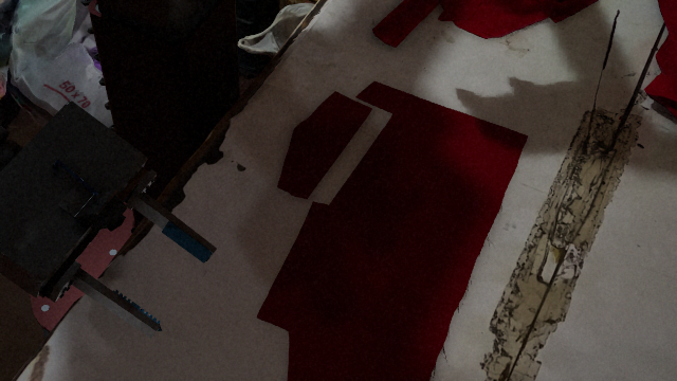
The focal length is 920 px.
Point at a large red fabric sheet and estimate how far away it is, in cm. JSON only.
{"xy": [437, 183], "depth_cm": 103.6}
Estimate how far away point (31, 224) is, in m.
0.73
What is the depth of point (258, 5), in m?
2.07
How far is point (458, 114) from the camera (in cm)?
109.9
